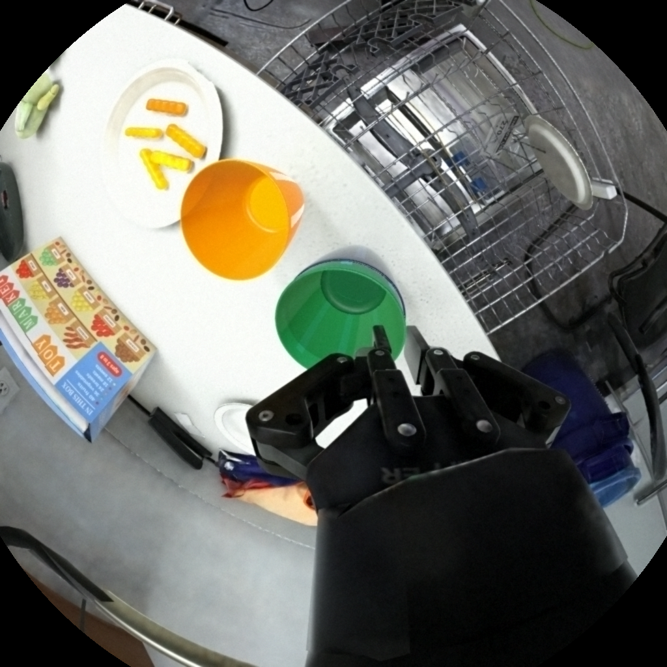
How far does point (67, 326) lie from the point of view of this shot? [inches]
Roughly 9.5 in from the viewpoint.
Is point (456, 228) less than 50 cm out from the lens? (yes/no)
no
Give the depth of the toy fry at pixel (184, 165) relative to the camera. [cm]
It's 18.2 cm away.
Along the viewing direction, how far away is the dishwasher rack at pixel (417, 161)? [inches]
Approximately 15.1 in.
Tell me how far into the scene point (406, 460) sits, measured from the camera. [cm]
Maybe 6.9 cm.
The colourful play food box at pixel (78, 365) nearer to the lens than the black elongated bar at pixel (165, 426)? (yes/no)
yes
